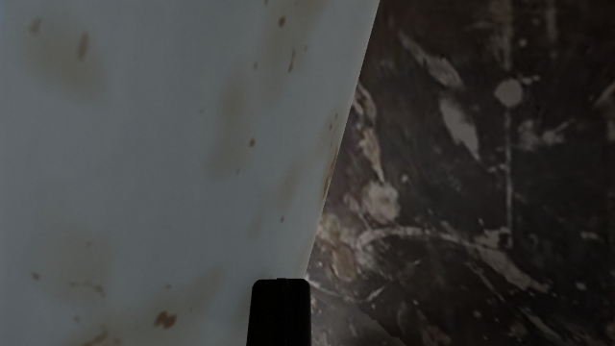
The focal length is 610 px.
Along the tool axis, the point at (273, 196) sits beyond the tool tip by 0.2 inches.
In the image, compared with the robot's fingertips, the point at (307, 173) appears higher.
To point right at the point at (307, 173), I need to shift 0.2 inches right and 0.9 inches up.
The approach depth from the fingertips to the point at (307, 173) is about 0.6 inches.
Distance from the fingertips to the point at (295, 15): 2.3 inches.
